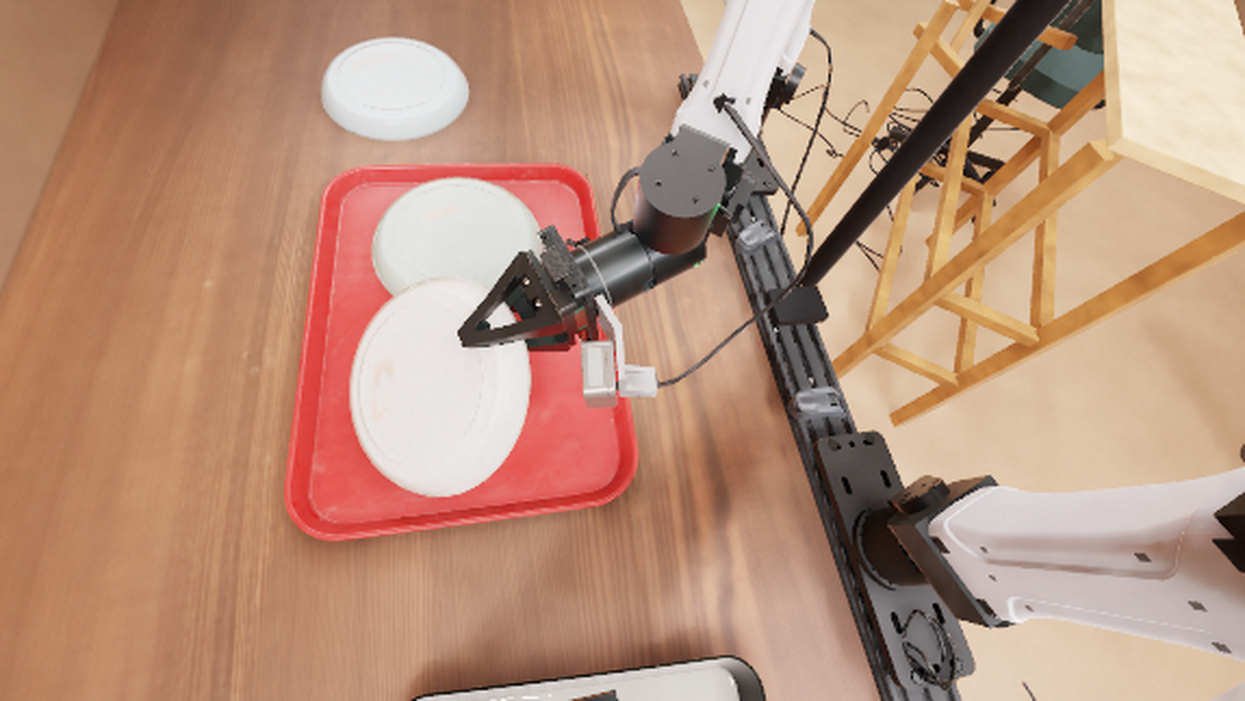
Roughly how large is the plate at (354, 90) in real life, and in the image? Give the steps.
True span ≈ 17.6 cm
Edges: (321, 88), (467, 88)
Apparent span = 467 - 321 = 146 px
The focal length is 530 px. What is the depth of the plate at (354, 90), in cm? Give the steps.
Depth = focal length × true span / apparent span = 530 × 17.6 / 146 = 63.9 cm
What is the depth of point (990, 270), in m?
1.74
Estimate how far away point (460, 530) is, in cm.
46.0
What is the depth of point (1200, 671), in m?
1.23
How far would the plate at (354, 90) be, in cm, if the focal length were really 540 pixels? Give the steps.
Depth = focal length × true span / apparent span = 540 × 17.6 / 146 = 65.1 cm
